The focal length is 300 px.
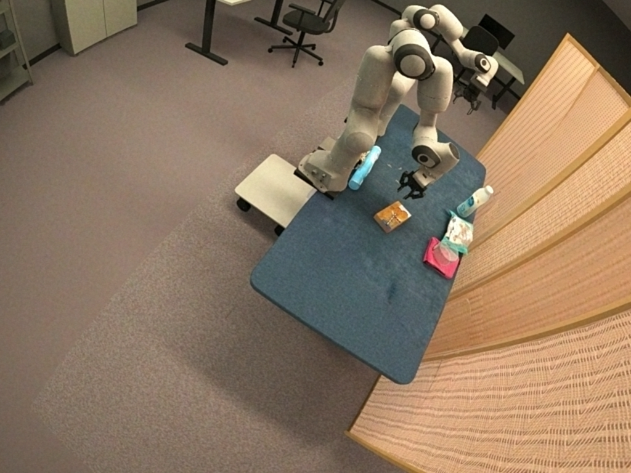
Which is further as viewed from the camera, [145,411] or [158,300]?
[158,300]

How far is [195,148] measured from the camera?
6.851 feet

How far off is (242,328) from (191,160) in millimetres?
1240

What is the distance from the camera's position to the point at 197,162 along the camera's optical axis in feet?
6.694

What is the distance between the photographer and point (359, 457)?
1.454 metres

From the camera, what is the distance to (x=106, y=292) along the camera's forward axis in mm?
1464

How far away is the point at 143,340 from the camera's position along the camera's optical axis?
1.426 m

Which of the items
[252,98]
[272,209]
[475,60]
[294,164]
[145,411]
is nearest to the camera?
[475,60]

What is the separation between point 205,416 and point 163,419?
0.767 feet

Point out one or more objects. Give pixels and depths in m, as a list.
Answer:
- blue cylinder (368, 165): 1.355 m

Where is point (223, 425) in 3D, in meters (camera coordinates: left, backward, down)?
(0.487, -1.356, 1.004)

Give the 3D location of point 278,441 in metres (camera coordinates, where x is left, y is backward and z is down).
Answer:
(0.203, -1.391, 1.119)

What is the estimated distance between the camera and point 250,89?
2559 millimetres

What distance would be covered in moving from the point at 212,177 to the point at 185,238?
0.499 metres

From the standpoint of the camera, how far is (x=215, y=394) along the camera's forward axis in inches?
55.97

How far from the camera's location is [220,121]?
2276mm

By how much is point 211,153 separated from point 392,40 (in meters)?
1.683
